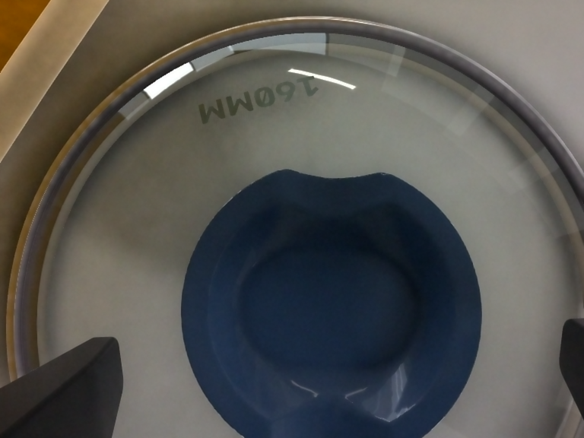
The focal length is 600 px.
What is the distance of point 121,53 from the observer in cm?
18.8

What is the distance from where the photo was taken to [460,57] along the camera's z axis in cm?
17.6

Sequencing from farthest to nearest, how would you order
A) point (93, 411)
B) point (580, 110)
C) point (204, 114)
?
point (580, 110)
point (204, 114)
point (93, 411)

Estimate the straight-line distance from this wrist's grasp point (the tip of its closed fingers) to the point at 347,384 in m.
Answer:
0.021

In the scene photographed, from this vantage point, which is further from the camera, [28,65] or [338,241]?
[338,241]

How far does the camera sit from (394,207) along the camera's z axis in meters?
0.124

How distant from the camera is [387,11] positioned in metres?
0.191

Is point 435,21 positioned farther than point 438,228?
Yes

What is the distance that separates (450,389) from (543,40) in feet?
0.411

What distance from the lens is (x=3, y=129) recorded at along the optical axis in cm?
11.0

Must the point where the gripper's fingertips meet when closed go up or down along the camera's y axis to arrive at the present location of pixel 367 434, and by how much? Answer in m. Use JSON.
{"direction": "down", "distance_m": 0.019}

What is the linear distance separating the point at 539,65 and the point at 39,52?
149 millimetres

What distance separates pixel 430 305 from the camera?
0.417ft

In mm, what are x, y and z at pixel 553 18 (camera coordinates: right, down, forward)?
(84, -64, 191)

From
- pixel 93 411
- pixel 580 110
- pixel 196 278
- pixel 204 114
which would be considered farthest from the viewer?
pixel 580 110

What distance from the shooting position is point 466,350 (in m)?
0.119

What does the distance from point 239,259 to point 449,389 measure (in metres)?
0.050

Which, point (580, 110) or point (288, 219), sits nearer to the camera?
point (288, 219)

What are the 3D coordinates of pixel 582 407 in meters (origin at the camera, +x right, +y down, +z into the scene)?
(0.049, 0.032, 0.100)

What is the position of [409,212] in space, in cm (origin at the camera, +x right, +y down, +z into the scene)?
(2.4, -0.1, 12.3)

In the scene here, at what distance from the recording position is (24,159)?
183 millimetres

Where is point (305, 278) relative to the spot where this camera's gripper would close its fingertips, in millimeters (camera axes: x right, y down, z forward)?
(-6, -12, 23)

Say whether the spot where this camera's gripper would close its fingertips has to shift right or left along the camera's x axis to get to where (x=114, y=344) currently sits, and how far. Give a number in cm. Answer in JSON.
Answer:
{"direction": "left", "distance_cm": 3.9}

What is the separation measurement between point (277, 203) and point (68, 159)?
8.0 centimetres

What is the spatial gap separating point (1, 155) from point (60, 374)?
0.048 meters

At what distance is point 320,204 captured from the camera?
12.9 cm
